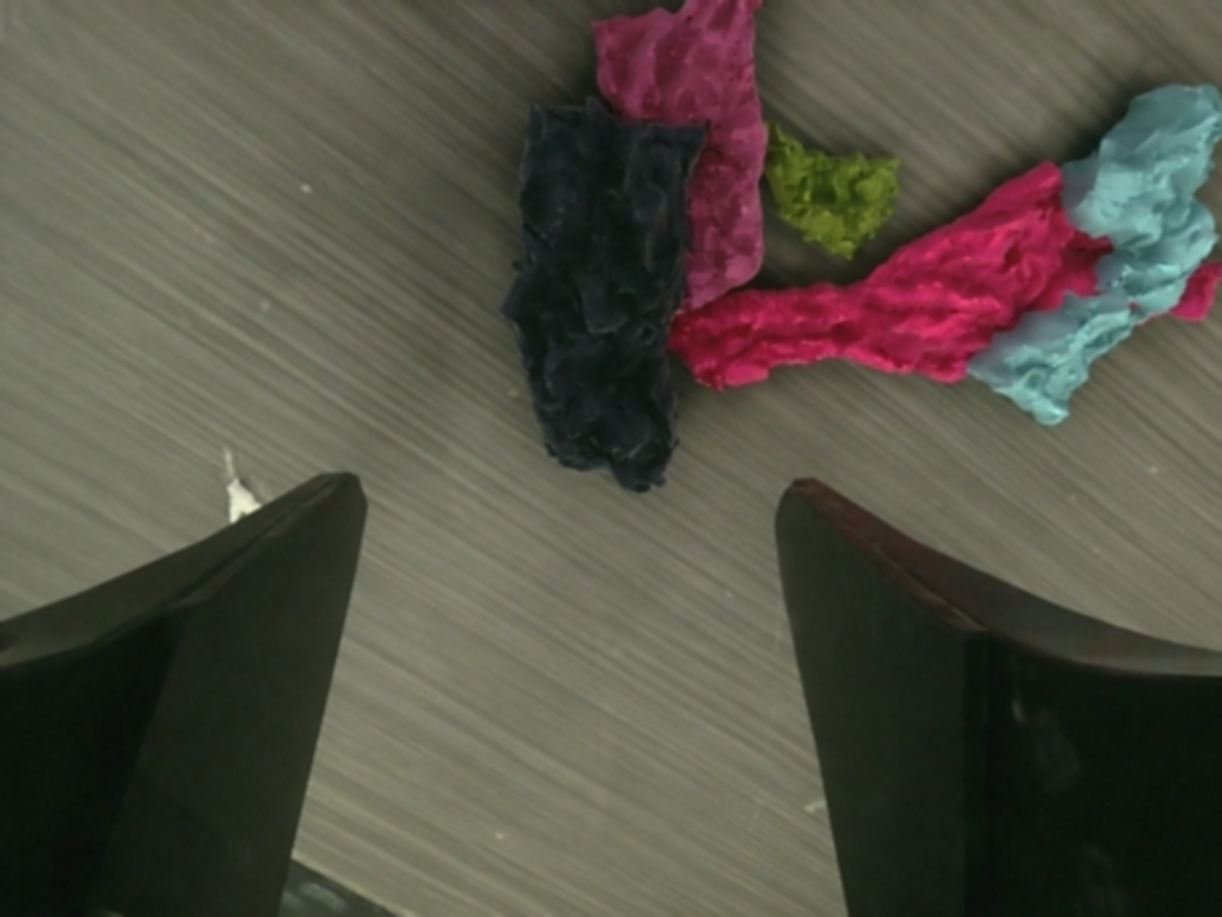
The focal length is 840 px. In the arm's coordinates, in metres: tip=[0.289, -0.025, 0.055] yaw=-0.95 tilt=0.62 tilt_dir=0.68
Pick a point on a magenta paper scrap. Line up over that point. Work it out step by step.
Magenta paper scrap: pixel (953, 297)
Going straight down, the gripper lands at: (581, 385)
Offset right in the picture: about 0.084 m
Offset up in the picture: about 0.020 m
Picture right, in the arm's axes = (cos(yaw), sin(yaw)) = (cos(-0.95), sin(-0.95)) = (0.582, -0.813)
Picture up, in the arm's axes = (-sin(yaw), cos(yaw)) = (0.813, 0.582)
Move = offset right * picture right + offset up * picture up = 0.084 * (0.582, -0.813) + 0.020 * (0.813, 0.582) = (0.065, -0.057) m
Target = tip + move = (0.289, -0.025) + (0.065, -0.057) = (0.354, -0.082) m
Length of the move = sqrt(0.065^2 + (-0.057)^2) = 0.086 m
Lined up before moving (within 0.02 m)? 0.086 >= 0.02, so no
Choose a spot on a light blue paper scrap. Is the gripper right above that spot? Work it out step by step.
Light blue paper scrap: pixel (1114, 190)
Going straight down, the gripper lands at: (581, 385)
Offset right in the picture: about 0.112 m
Offset up in the picture: about 0.043 m
Picture right, in the arm's axes = (cos(yaw), sin(yaw)) = (cos(-0.95), sin(-0.95)) = (0.582, -0.813)
Picture up, in the arm's axes = (-sin(yaw), cos(yaw)) = (0.813, 0.582)
Move = offset right * picture right + offset up * picture up = 0.112 * (0.582, -0.813) + 0.043 * (0.813, 0.582) = (0.100, -0.066) m
Target = tip + move = (0.289, -0.025) + (0.100, -0.066) = (0.389, -0.091) m
Length of the move = sqrt(0.100^2 + (-0.066)^2) = 0.120 m
Lined up (within 0.02 m)? 0.120 >= 0.02, so no
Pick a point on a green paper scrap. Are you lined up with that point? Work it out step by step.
Green paper scrap: pixel (848, 214)
Going straight down, the gripper lands at: (581, 385)
Offset right in the picture: about 0.060 m
Offset up in the picture: about 0.037 m
Picture right, in the arm's axes = (cos(yaw), sin(yaw)) = (cos(-0.95), sin(-0.95)) = (0.582, -0.813)
Picture up, in the arm's axes = (-sin(yaw), cos(yaw)) = (0.813, 0.582)
Move = offset right * picture right + offset up * picture up = 0.060 * (0.582, -0.813) + 0.037 * (0.813, 0.582) = (0.065, -0.027) m
Target = tip + move = (0.289, -0.025) + (0.065, -0.027) = (0.354, -0.052) m
Length of the move = sqrt(0.065^2 + (-0.027)^2) = 0.070 m
Lined up (within 0.02 m)? 0.070 >= 0.02, so no
